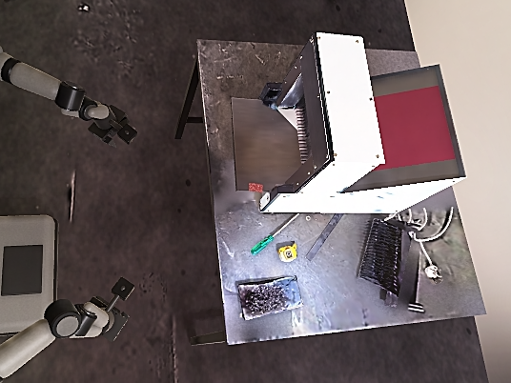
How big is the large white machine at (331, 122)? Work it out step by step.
Real span: about 68.9 cm
Edge pixels: (231, 122), (453, 122)
Span in the image = 453 - 231 = 222 px
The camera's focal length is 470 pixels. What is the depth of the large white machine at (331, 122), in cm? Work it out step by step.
Depth = focal length * real span / span in the image = 470 * 68.9 / 222 = 145.9 cm
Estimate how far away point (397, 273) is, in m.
1.587
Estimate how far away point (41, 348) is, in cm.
95.0
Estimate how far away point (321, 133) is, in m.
1.225
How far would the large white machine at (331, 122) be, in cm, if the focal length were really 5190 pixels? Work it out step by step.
Depth = focal length * real span / span in the image = 5190 * 68.9 / 222 = 1610.8 cm
